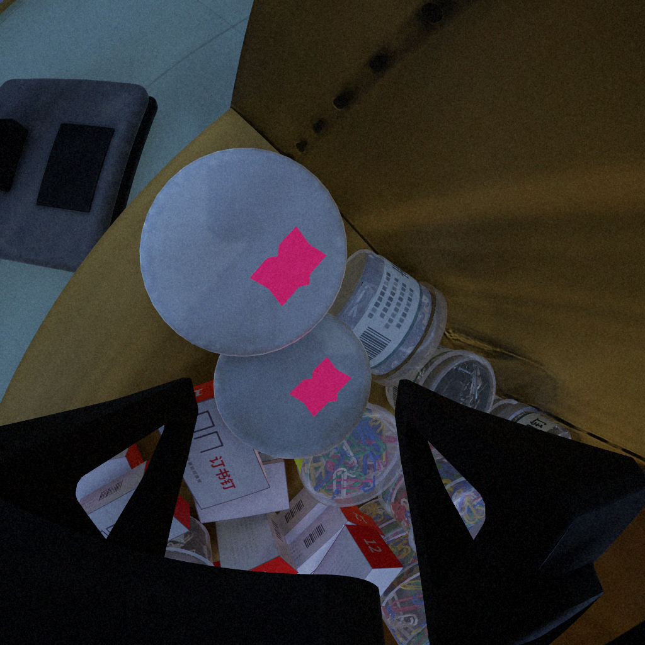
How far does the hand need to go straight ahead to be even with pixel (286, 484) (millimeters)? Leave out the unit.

31

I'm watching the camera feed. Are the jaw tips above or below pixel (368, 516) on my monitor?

above

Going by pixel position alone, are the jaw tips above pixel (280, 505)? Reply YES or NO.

YES

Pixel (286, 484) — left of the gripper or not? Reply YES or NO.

YES

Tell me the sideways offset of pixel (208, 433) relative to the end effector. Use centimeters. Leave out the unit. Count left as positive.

3.7

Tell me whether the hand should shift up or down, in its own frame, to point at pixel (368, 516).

down

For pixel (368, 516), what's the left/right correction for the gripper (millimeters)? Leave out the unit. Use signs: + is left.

-38

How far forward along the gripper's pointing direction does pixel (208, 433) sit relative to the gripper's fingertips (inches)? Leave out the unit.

0.5

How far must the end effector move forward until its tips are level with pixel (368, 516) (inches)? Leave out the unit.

1.4

